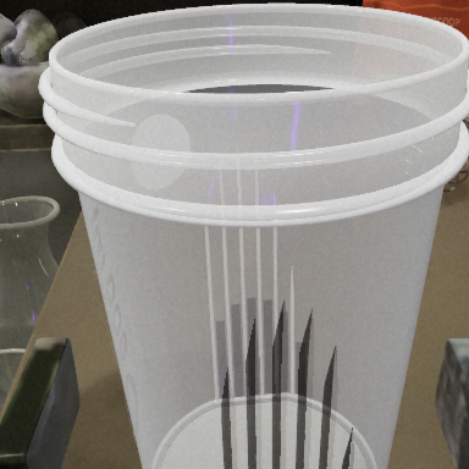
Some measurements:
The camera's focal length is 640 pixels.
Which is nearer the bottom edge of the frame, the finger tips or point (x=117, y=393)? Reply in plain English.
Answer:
Point (x=117, y=393) is nearer the bottom of the frame than the finger tips.
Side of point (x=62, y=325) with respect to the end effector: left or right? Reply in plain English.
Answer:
To bring the tool in line with point (x=62, y=325), nudge it left.
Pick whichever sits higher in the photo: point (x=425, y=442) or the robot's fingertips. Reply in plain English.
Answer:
In the photo, the robot's fingertips appear higher than point (x=425, y=442).
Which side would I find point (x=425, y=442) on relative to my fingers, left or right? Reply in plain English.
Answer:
From the hand's current position, point (x=425, y=442) is to the right.
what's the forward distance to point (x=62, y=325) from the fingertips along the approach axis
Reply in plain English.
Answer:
Point (x=62, y=325) lies ahead of the gripper tips, along the gripper axis, by 9.1 centimeters.
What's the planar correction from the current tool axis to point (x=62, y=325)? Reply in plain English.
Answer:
The sideways and vertical offset from the gripper's axis to point (x=62, y=325) is 8.1 centimeters left and 6.5 centimeters down.
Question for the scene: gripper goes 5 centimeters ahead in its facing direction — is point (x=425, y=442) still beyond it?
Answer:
no
